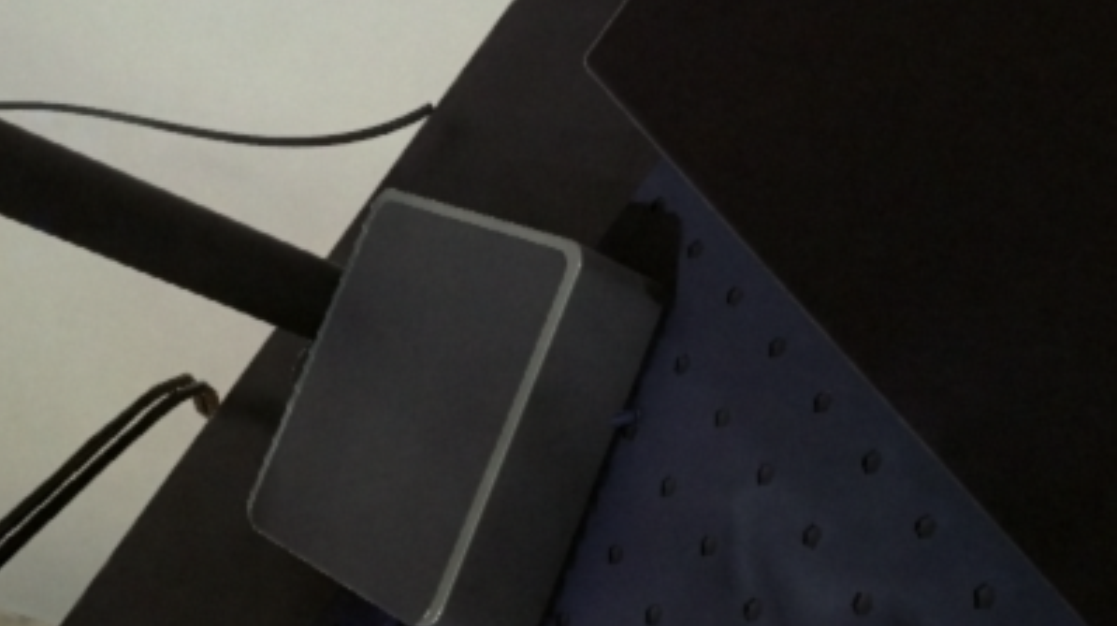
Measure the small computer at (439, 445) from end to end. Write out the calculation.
Actual span ≈ 11.8 cm
Endpoints: (376, 606), (527, 227)
Apparent span = √((527 − 376)² + (606 − 227)²) = 408 px
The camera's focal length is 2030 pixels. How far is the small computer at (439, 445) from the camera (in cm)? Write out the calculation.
Distance from the camera = focal length × actual span / apparent span = 2030 × 11.8 / 408 = 58.7 cm
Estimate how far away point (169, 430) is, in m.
1.66
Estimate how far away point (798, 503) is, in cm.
53.1
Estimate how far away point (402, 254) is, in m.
0.65
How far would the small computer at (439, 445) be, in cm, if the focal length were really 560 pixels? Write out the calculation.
Distance from the camera = focal length × actual span / apparent span = 560 × 11.8 / 408 = 16.2 cm
